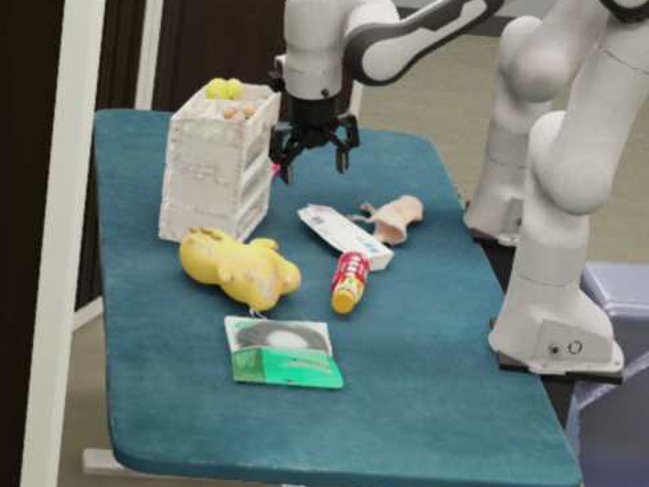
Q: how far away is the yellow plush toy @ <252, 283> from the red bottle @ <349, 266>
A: 0.7 feet
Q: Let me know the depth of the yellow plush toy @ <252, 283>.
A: 10.8 feet
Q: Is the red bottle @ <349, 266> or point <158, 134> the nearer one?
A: the red bottle @ <349, 266>
